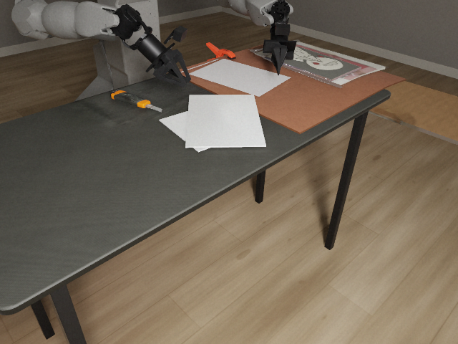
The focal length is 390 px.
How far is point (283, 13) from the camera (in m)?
1.228
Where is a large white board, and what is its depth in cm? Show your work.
Position in the image: (232, 118)
Edges: (187, 121), (260, 121)
Size in the image = 260 - 187 = 73 px
True size ≈ 20.1 cm
Depth = focal length × true size / size in the image = 390 × 20.1 / 73 = 107.4 cm
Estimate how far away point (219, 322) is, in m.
1.353
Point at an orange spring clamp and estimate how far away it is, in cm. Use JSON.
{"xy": [220, 52], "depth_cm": 149.6}
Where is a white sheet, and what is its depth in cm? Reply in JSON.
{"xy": [253, 82], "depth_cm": 128.6}
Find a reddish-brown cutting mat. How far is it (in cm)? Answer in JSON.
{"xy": [302, 109], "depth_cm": 113.6}
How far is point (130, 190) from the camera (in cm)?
81.5
